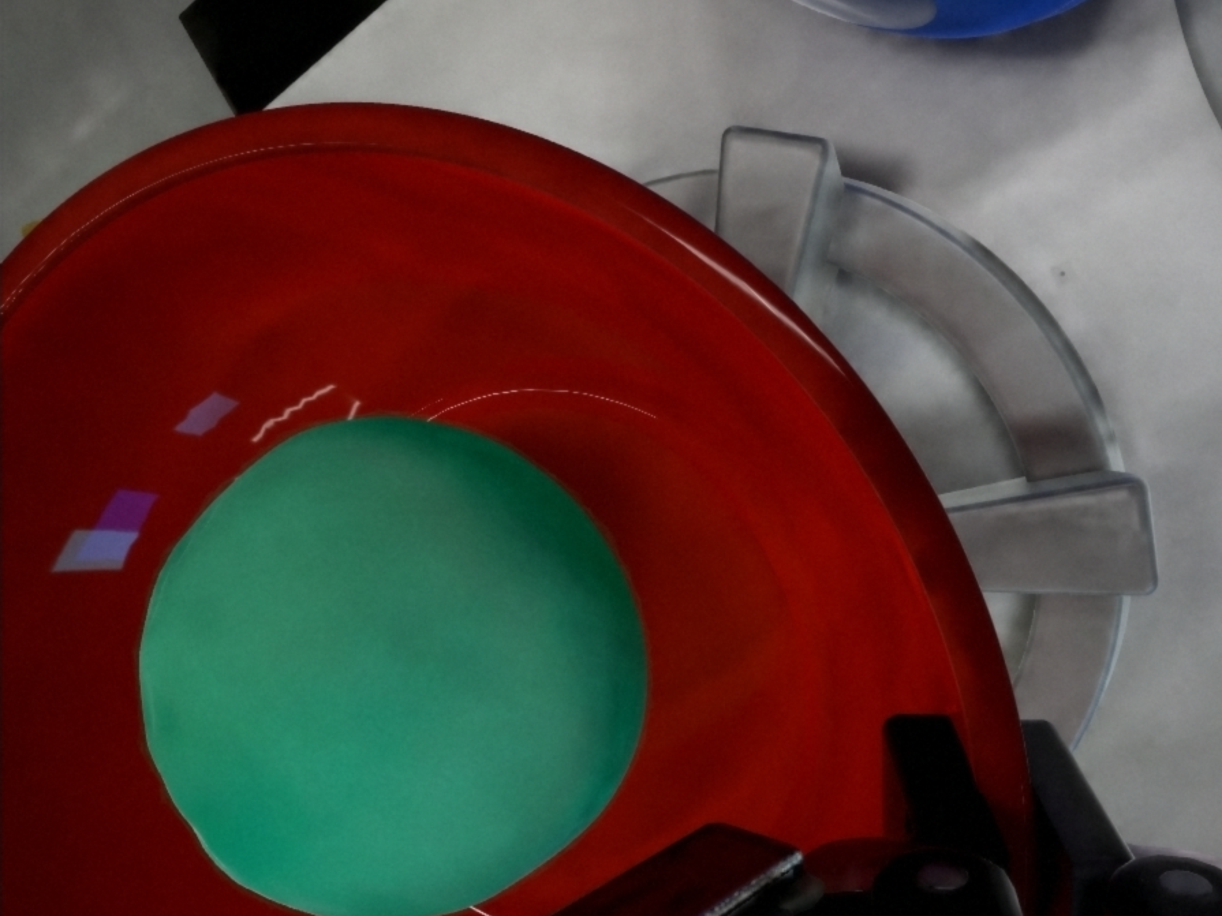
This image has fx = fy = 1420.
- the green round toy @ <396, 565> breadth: 2.5 inches.
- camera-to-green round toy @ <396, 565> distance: 6.4 inches.
